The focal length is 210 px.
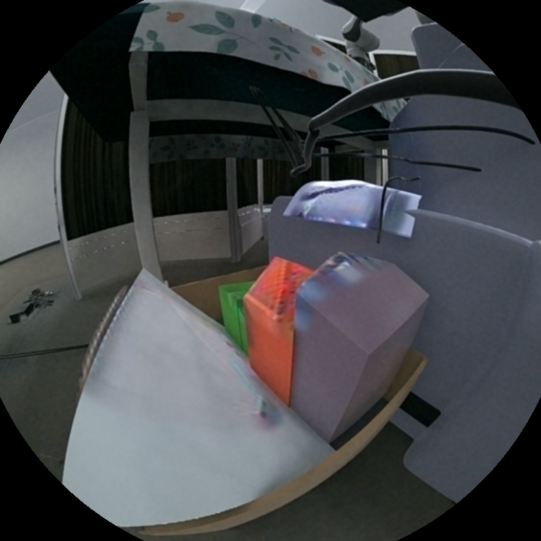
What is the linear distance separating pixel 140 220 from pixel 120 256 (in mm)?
632

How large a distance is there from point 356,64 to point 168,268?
47.34 inches

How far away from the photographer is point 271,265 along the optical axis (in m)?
0.202

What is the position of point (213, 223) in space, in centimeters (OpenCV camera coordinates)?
(-29.9, -24.7, 103.7)

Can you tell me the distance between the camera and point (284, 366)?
161mm

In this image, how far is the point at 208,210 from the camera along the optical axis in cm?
102.5

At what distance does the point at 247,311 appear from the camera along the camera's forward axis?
0.608ft

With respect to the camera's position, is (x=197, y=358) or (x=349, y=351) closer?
(x=349, y=351)

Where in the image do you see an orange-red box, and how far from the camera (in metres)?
(276, 307), 0.162 metres

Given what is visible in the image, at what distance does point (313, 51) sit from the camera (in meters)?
0.207

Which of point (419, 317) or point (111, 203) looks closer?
point (419, 317)

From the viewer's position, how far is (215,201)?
3.316 feet

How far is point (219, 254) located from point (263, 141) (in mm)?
655

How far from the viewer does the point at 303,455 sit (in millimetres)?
113

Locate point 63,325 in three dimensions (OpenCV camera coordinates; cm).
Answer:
(-83.2, 22.3, 50.5)

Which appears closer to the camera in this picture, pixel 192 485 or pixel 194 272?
pixel 192 485

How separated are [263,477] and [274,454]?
2.5 cm

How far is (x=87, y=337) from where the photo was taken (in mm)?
477
